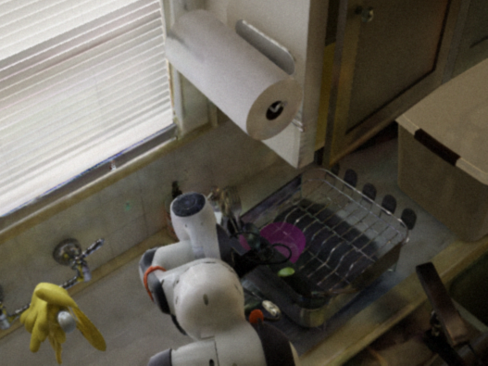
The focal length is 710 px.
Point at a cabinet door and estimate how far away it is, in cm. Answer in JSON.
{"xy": [373, 58], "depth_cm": 142.8}
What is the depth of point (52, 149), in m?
1.514
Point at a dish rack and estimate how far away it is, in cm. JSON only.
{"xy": [318, 320], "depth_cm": 156.8}
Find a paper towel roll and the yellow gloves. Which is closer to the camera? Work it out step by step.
Paper towel roll: pixel (236, 68), depth ≈ 130.8 cm
Yellow gloves: pixel (38, 316), depth ≈ 151.7 cm
Comparison: 130.8 < 151.7
Closer: paper towel roll
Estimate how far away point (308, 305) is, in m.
1.537
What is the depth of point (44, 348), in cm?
179.2
